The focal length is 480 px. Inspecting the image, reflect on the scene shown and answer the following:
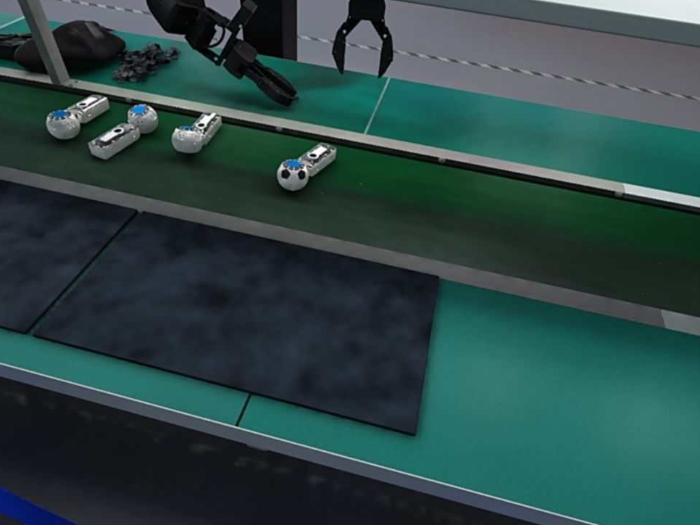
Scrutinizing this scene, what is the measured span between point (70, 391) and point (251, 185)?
1.700 feet

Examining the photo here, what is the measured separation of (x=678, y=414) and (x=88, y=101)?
51.92 inches

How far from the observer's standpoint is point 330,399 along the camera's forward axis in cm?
64.7

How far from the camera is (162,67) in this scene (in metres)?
1.351

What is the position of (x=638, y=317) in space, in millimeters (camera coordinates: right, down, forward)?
(486, 92, 807)

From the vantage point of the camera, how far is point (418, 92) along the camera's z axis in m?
1.360

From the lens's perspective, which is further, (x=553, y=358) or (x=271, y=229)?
(x=271, y=229)

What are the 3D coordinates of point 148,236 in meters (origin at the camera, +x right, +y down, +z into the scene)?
(-0.356, -0.045, 0.847)

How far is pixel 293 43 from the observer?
1795mm

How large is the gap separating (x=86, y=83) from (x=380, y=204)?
86.5 cm

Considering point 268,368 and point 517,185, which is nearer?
point 268,368

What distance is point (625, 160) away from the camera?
46.25 inches

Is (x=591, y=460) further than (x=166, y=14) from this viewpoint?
No

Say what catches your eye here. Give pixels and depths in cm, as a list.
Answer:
- black mesh bag [92, 46]: 128.1 cm
- electronic gadget [324, 155]: 105.3 cm
- white gadget [57, 126]: 104.5 cm

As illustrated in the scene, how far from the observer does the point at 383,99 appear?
131.2cm

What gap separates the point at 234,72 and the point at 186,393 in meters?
0.827

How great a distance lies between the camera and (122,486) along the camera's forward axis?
1232 millimetres

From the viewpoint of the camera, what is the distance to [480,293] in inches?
32.31
